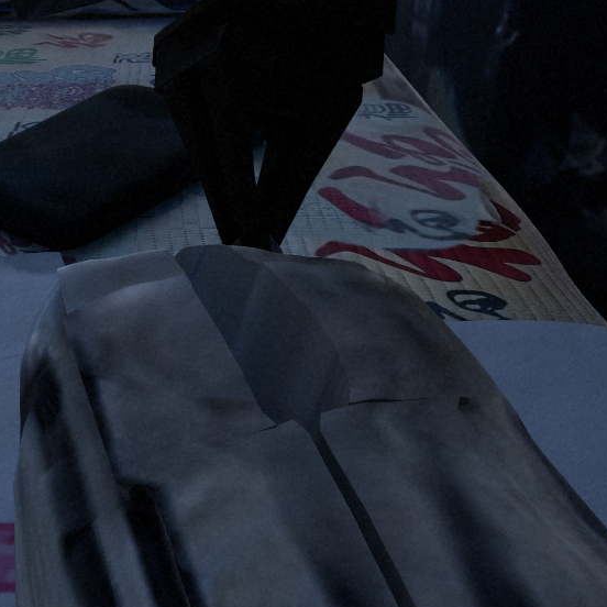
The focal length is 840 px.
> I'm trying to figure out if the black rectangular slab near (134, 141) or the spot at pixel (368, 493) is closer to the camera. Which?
the spot at pixel (368, 493)
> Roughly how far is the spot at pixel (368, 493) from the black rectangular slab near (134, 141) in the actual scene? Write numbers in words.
fifty-seven centimetres
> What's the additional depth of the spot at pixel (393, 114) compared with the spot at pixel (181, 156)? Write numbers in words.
twenty-one centimetres
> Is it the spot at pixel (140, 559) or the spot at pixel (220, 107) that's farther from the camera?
the spot at pixel (220, 107)
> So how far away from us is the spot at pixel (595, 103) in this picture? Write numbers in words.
one hundred eleven centimetres
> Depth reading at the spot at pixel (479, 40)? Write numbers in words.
one hundred seventeen centimetres
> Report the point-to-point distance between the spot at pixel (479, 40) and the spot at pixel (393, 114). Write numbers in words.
thirty-four centimetres
